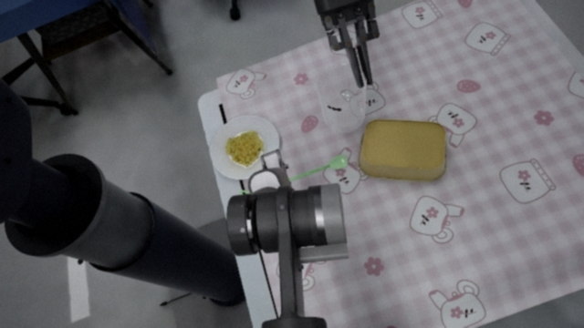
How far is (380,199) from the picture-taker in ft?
2.528

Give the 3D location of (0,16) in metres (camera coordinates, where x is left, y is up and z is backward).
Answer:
(1.154, 0.583, -1.559)

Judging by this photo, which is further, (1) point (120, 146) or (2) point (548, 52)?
(1) point (120, 146)

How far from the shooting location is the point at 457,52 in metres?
0.872

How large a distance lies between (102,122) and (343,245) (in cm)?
197.8

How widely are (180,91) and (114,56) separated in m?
0.512

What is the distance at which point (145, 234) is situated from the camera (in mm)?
828

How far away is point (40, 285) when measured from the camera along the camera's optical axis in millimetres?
1707

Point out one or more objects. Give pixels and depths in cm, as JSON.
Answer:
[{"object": "clear drinking glass", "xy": [335, 90], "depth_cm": 71.2}, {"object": "white round plate", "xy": [218, 153], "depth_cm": 87.1}, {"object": "yellow rectangular container", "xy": [401, 148], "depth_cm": 76.0}, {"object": "blue side table", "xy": [14, 16], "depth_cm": 157.4}]

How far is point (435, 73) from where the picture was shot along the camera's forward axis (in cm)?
86.1

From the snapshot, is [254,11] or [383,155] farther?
[254,11]

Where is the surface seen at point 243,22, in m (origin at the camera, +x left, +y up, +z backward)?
(0.261, 0.760, -2.109)

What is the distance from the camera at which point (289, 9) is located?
2.082 m

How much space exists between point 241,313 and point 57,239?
3.105 ft

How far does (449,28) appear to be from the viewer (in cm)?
90.1

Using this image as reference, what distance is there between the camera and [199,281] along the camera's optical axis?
3.683 feet

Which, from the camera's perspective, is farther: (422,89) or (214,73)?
(214,73)

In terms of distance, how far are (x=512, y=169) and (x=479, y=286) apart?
0.760 feet
